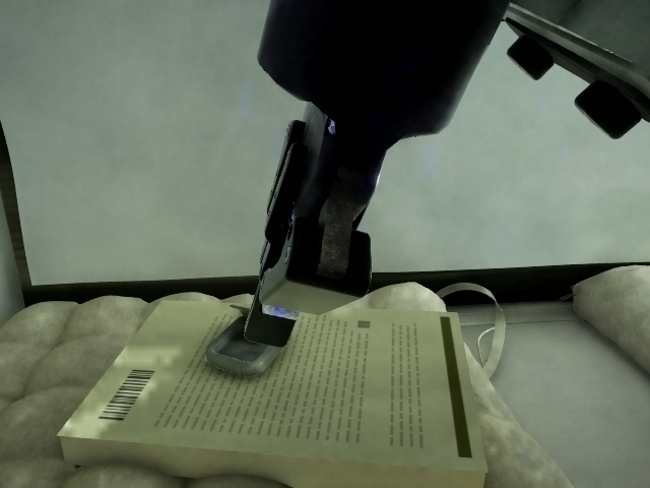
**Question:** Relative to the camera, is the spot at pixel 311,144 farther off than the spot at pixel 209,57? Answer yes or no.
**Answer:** No

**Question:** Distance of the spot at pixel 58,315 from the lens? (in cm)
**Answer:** 42.8 cm

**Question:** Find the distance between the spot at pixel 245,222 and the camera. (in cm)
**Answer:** 48.6 cm

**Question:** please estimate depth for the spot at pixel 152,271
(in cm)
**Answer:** 49.3 cm

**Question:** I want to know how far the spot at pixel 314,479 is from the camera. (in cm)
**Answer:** 25.2 cm

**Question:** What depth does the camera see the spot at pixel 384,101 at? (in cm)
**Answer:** 14.9 cm

